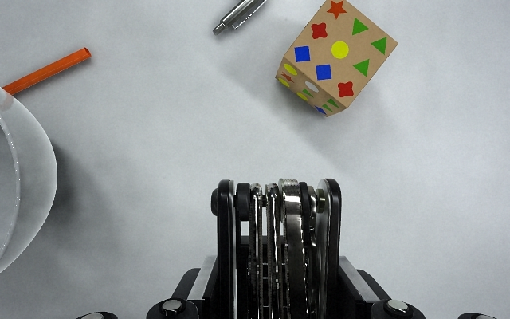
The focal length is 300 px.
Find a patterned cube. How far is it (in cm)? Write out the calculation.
Pixel: (351, 58)
Edge pixels: (302, 98), (366, 16)
Span in the image = √((366 - 302)² + (98 - 16)²) = 104 px
True span ≈ 6.9 cm
Distance from the camera = focal length × true span / span in the image = 300 × 6.9 / 104 = 19.9 cm
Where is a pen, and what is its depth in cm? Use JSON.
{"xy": [225, 20], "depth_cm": 23.2}
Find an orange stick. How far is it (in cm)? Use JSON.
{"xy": [67, 60], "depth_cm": 23.3}
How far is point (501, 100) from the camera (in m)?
0.25
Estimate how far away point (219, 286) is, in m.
0.10
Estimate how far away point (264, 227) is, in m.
0.25
